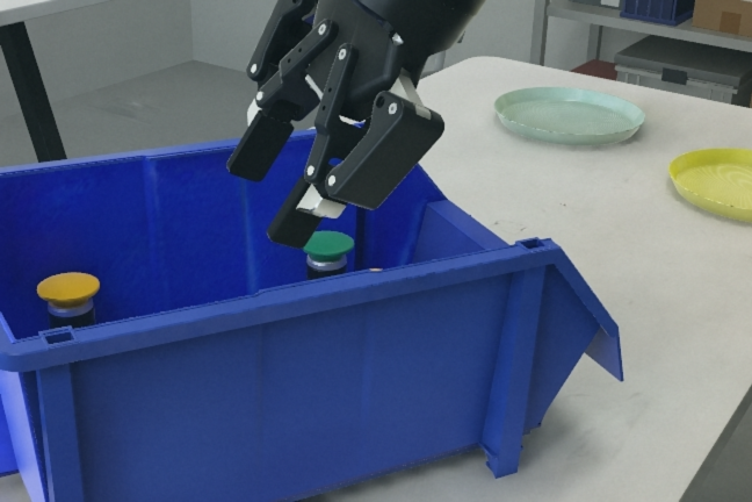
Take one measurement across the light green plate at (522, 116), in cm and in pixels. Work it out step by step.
True size ≈ 18.4 cm
Edges: (495, 110), (642, 122)
Size in the image = √((642 − 495)² + (122 − 110)²) = 147 px
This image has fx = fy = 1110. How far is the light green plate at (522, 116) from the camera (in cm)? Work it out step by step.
Distance = focal length × true size / size in the image = 1110 × 18.4 / 147 = 138.9 cm
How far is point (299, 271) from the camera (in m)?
0.86
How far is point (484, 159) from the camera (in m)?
1.27
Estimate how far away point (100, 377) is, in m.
0.57
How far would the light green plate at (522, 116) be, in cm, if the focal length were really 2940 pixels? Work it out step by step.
Distance = focal length × true size / size in the image = 2940 × 18.4 / 147 = 368.0 cm
